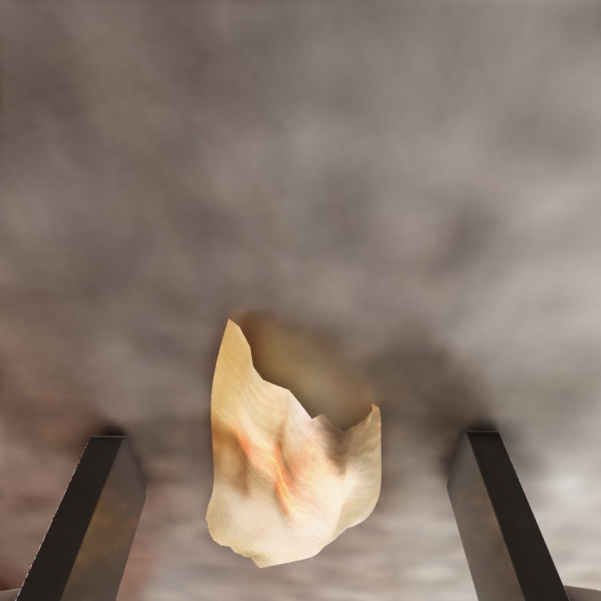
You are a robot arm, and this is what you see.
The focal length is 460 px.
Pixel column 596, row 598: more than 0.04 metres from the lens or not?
yes
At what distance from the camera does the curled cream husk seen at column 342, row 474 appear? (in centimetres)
8.5
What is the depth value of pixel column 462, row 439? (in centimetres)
9.4
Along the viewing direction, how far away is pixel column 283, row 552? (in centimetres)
10.4
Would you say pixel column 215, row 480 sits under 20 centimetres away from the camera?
yes
